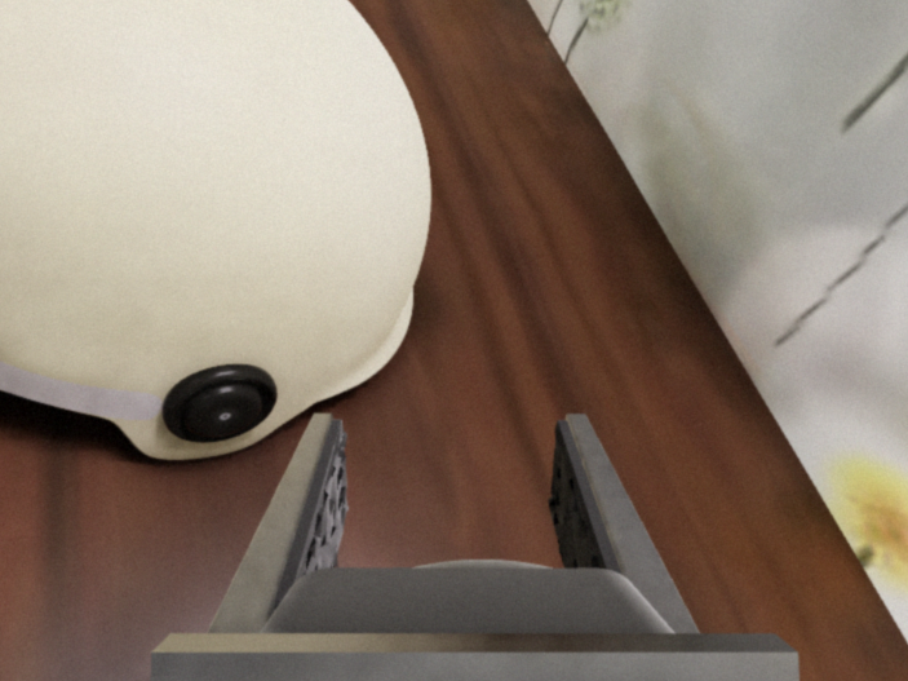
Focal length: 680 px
jaw alignment to the surface at (408, 224): 1.5 centimetres left / 2.0 centimetres up
the surface at (565, 253) side-to-side offset from the gripper axis: 7.9 centimetres right
tool tip to the surface at (408, 224) along axis: 14.5 centimetres
